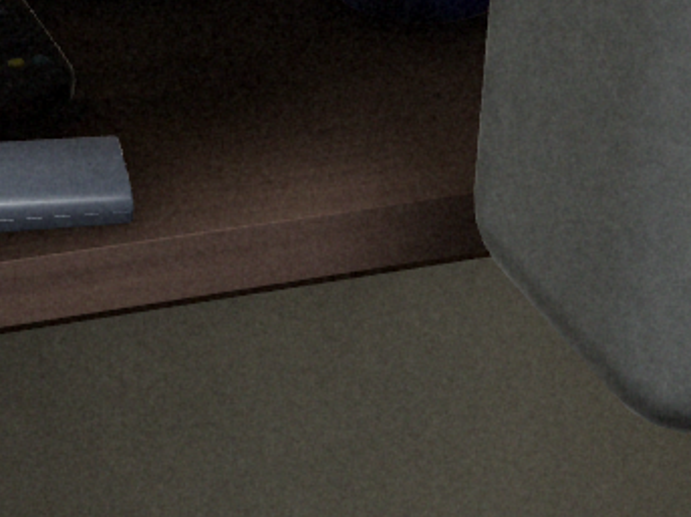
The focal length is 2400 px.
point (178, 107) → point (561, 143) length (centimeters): 41
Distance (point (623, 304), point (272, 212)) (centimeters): 35
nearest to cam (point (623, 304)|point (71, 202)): point (623, 304)
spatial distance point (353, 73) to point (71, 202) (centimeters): 15
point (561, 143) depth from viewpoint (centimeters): 47
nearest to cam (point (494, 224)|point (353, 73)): point (494, 224)
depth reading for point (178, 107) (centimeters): 86
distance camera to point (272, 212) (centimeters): 80
